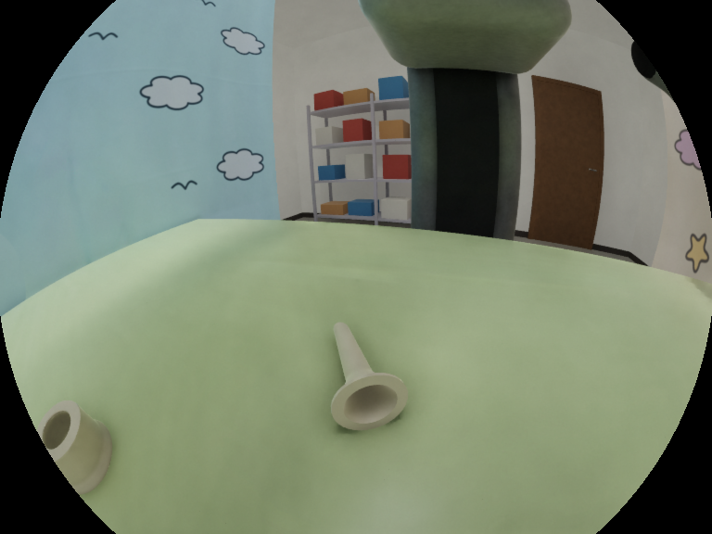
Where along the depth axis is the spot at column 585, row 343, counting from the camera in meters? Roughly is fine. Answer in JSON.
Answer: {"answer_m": 0.08}
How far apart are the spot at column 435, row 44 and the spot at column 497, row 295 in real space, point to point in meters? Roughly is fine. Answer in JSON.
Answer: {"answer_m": 0.25}
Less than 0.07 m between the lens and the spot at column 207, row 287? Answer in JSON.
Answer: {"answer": false}
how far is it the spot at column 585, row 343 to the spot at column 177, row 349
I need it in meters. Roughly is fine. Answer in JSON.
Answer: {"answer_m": 0.19}
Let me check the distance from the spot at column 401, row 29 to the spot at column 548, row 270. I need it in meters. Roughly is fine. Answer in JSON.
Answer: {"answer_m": 0.25}
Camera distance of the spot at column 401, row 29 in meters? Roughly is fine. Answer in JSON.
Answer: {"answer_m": 0.15}
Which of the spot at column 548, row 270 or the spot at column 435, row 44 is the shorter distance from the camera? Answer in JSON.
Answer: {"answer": "spot at column 548, row 270"}
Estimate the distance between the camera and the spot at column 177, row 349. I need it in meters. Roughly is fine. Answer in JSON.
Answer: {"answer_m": 0.09}
